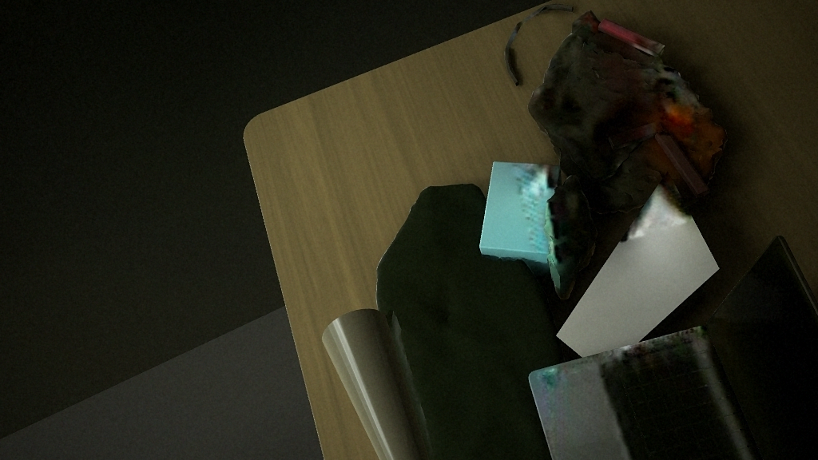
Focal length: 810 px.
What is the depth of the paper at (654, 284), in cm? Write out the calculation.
Physical span: about 11.2 cm
Edges: (610, 254), (681, 302)
Span in pixels = sqrt((681 - 610)^2 + (302 - 254)^2) = 86 px
Distance = focal length * physical span / span in pixels = 810 * 11.2 / 86 = 105.5 cm
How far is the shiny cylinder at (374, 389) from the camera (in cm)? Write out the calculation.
Physical span: about 7.7 cm
Edges: (349, 397), (405, 380)
Span in pixels = sqrt((405 - 349)^2 + (397 - 380)^2) = 59 px
Distance = focal length * physical span / span in pixels = 810 * 7.7 / 59 = 105.7 cm
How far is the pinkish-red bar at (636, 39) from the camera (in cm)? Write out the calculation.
Physical span: about 11.6 cm
Edges: (600, 23), (663, 52)
Span in pixels = sqrt((663 - 600)^2 + (52 - 23)^2) = 69 px
Distance = focal length * physical span / span in pixels = 810 * 11.6 / 69 = 136.2 cm
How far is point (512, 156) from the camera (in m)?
1.314
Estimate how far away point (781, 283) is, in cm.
81.1
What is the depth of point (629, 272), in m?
1.089
